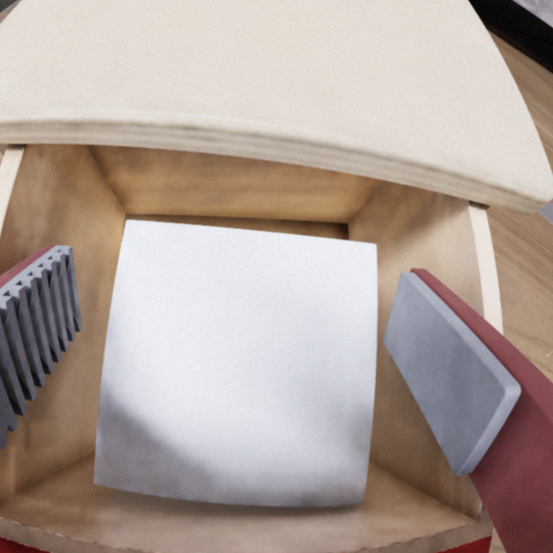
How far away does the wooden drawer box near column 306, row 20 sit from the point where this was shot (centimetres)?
7.1
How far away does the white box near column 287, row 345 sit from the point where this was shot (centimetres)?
8.3
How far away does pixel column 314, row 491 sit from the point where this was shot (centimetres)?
7.5
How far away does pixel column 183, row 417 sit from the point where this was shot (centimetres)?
7.5
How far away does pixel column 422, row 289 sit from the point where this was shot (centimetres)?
6.8
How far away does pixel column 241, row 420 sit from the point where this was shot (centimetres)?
7.7
